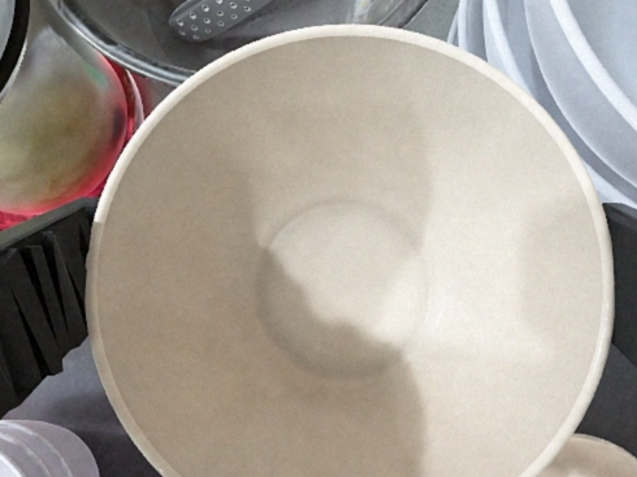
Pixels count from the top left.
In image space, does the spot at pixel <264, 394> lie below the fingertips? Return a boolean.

true

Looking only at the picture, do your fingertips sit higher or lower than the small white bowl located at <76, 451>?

higher

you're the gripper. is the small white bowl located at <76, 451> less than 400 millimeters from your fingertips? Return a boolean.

true

